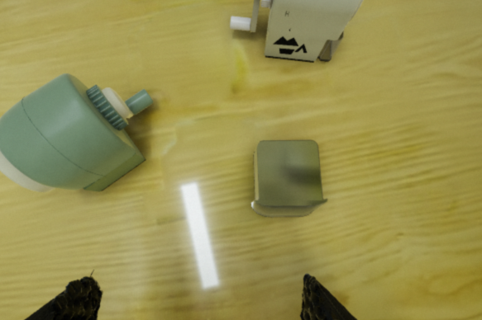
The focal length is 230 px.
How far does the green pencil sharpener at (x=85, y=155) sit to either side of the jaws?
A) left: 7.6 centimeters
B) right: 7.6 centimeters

A)

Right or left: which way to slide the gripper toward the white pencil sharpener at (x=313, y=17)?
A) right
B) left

A)

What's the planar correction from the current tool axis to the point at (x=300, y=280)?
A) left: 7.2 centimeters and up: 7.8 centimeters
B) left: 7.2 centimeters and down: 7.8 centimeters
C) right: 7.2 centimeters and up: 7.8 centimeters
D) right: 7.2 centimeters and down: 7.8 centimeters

D)

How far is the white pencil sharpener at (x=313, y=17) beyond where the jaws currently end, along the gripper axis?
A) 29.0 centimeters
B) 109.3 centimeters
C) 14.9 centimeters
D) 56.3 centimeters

C)

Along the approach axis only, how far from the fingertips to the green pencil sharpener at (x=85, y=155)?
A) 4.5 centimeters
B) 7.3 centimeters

B)

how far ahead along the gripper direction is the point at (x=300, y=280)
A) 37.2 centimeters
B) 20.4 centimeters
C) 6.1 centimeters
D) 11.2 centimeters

C)

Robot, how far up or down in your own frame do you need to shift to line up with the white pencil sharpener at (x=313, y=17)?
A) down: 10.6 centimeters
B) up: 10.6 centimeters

B)

